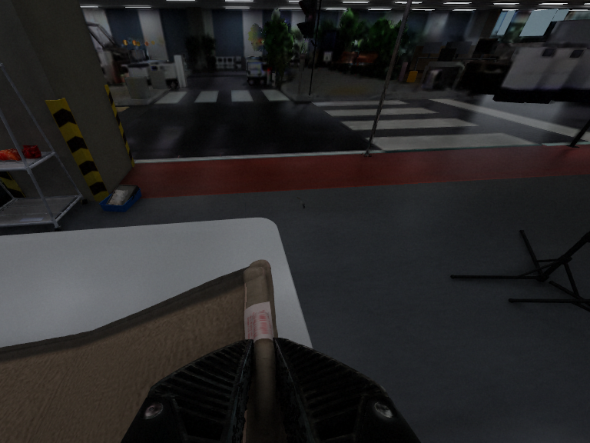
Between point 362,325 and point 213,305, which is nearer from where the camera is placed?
point 213,305

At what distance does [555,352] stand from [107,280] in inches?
68.12

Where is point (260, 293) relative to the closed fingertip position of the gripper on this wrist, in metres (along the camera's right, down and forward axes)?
(-0.006, -0.018, 0.031)

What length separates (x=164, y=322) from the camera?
168 mm

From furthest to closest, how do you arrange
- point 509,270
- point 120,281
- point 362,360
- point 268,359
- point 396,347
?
point 509,270 → point 396,347 → point 362,360 → point 120,281 → point 268,359

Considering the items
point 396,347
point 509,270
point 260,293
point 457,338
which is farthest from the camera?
point 509,270

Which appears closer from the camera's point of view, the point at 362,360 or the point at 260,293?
the point at 260,293

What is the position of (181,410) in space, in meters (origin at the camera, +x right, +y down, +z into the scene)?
(-0.032, 0.052, 0.058)

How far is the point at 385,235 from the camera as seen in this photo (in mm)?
1791

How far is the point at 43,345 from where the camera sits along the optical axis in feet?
0.620

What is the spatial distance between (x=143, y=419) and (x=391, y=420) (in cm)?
6.4

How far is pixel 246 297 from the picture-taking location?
147mm

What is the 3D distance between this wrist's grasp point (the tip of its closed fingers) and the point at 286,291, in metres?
0.235

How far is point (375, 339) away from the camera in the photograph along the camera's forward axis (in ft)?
3.751

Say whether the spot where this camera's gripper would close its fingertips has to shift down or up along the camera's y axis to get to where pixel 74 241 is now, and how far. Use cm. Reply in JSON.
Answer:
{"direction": "up", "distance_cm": 2.3}

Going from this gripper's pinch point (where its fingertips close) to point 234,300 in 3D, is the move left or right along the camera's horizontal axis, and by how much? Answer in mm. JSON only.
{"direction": "left", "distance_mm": 27}

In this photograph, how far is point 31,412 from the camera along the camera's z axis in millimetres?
147

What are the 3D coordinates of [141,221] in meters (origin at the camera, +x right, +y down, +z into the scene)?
(-1.212, 0.024, 1.633)

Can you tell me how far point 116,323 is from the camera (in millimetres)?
194

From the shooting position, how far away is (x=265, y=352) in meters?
0.098

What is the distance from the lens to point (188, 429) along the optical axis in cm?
5.8

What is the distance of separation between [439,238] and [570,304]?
0.632m

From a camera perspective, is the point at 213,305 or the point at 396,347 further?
the point at 396,347

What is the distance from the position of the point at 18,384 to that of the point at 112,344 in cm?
9.7

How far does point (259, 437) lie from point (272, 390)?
0.016 m

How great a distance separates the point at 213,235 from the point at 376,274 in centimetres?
125.3

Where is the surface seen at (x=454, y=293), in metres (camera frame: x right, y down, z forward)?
(0.821, 0.405, 1.430)
